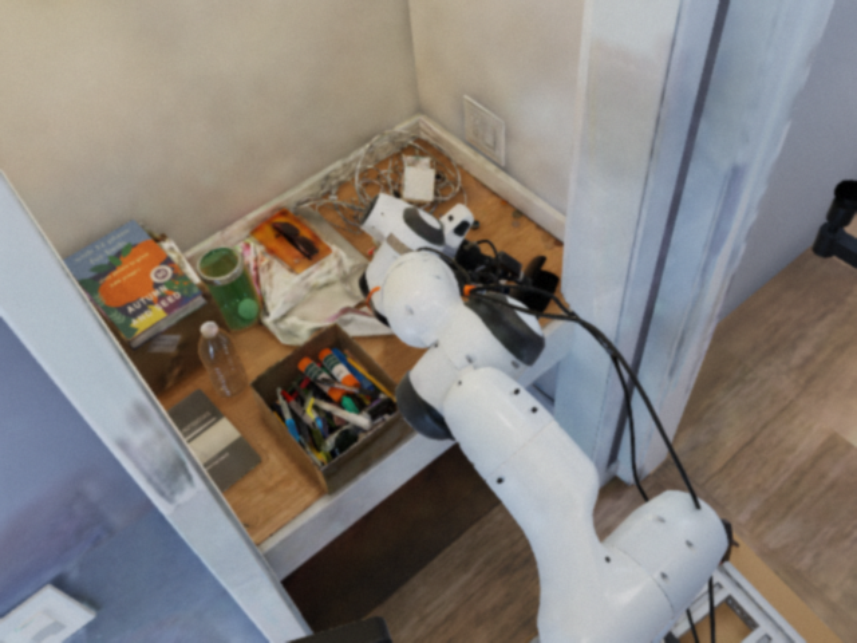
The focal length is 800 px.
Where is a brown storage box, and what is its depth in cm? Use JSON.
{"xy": [275, 378], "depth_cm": 146.0}
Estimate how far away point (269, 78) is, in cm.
155.2
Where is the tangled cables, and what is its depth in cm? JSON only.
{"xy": [360, 198], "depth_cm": 172.8}
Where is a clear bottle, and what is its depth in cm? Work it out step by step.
Pixel: (222, 371)
Opposite edges: (206, 370), (239, 357)
Size in the image = √((239 - 206)² + (370 - 357)²) = 35 px
Actual size ≈ 6.5 cm
Depth = focal length · actual size / size in the image = 800 · 6.5 / 35 = 148.6 cm
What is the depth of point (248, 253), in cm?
172.5
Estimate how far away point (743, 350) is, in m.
2.37
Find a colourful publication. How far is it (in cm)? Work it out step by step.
Pixel: (157, 286)
Opposite edges: (100, 310), (167, 255)
Size in the image = √((167 - 100)² + (310 - 255)²) = 87 px
Actual size ≈ 15.6 cm
Depth = focal length · actual size / size in the image = 800 · 15.6 / 87 = 143.4 cm
